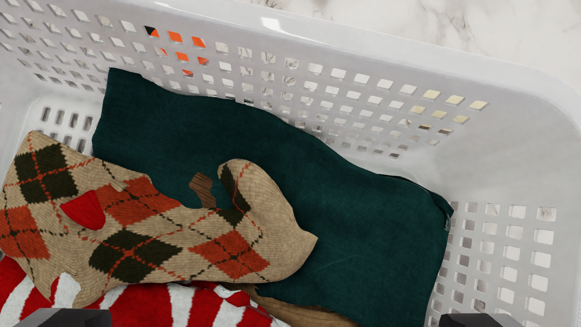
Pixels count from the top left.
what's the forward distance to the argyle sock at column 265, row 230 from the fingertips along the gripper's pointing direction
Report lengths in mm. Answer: 113 millimetres
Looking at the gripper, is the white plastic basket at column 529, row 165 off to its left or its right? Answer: right
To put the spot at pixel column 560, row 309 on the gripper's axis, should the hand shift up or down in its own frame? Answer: down
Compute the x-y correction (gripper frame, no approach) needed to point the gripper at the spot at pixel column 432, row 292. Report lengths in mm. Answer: right 89 millimetres, down 41 millimetres
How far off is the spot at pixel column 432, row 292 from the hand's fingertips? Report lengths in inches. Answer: 5.9 inches
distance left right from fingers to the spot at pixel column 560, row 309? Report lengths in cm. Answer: right 10.9 centimetres
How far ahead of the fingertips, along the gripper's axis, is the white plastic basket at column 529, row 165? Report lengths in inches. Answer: 3.0 inches
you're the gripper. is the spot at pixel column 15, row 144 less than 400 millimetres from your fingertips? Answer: yes
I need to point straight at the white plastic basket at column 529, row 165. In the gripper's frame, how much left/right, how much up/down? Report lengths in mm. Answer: right 115 millimetres, up 35 millimetres
